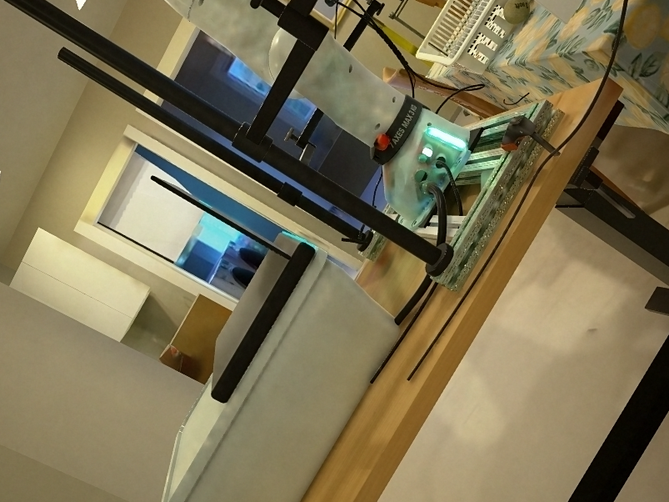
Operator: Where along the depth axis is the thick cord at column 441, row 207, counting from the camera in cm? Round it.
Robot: Around 87cm.
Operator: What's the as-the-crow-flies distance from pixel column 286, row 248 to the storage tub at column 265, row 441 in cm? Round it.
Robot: Around 33cm.
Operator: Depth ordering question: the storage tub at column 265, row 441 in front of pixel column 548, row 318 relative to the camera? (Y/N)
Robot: Y.
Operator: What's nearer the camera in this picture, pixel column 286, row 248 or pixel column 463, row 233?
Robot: Pixel column 463, row 233.
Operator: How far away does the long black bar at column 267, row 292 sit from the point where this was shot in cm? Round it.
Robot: Around 88cm.
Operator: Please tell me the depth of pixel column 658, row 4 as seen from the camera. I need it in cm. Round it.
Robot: Around 101cm.
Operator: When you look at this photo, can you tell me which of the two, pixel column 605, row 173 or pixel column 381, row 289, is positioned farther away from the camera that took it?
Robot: Pixel column 605, row 173.
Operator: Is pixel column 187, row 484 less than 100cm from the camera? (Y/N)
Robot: Y.
